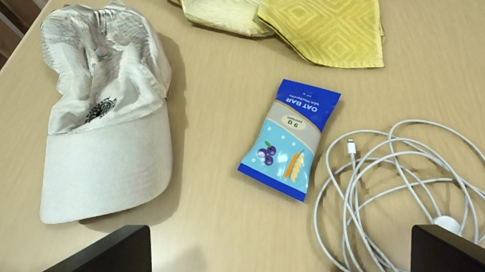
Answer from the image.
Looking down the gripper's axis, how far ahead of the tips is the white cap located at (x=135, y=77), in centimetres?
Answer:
16.7 centimetres or so.
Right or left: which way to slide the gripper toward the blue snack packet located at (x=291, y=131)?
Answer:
Right, that's it.
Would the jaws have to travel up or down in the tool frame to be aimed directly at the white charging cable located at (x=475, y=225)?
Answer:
Go down.
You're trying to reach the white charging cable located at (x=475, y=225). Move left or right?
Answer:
That's right.
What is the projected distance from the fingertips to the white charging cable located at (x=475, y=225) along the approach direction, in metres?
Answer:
0.136 metres forward.
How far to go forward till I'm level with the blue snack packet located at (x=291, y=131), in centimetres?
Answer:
Around 17.6 centimetres forward.
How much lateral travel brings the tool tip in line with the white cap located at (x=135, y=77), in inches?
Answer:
5.6 inches to the left, more or less.
